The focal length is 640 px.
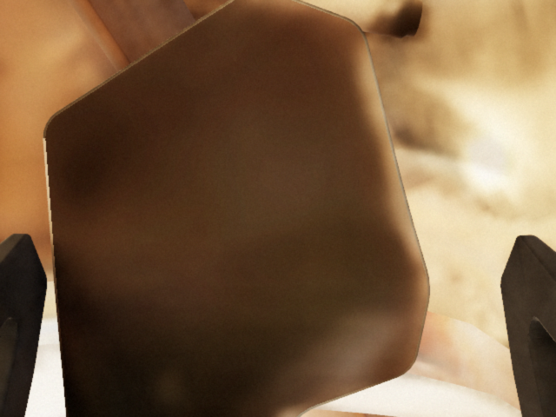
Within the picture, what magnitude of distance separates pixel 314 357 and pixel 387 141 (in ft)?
0.135

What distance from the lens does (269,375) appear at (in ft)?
0.385

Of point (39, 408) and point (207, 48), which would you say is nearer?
point (207, 48)

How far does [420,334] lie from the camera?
116 millimetres

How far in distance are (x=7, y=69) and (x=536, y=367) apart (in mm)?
110

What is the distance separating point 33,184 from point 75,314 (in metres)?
0.034

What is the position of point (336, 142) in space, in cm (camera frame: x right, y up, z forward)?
(1.0, 1.2, 11.4)

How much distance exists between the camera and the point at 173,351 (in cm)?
11.8

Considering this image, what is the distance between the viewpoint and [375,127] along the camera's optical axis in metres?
0.113

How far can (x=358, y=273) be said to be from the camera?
115mm

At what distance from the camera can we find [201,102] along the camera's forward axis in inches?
4.45

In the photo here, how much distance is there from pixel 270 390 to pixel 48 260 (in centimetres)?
6.1

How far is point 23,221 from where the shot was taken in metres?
0.140

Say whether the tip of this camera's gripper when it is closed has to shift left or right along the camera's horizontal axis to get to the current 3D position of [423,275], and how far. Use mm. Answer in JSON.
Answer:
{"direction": "right", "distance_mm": 27}

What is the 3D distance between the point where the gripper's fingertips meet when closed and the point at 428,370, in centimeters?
4.1

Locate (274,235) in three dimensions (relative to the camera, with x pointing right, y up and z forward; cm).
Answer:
(-0.1, -0.5, 11.5)

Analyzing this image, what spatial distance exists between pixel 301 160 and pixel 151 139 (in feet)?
0.088

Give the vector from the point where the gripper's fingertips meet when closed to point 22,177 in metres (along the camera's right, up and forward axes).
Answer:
(-0.053, 0.015, 0.015)

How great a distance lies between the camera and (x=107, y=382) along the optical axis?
4.66 inches

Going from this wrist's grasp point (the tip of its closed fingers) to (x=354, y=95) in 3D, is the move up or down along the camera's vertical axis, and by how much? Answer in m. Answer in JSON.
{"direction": "up", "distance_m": 0.029}

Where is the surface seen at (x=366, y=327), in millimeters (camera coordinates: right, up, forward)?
(16, -21, 116)

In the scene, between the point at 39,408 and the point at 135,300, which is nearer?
the point at 135,300

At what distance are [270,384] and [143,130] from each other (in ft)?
0.169

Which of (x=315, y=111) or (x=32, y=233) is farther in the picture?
(x=32, y=233)

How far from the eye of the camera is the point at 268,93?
0.113 m
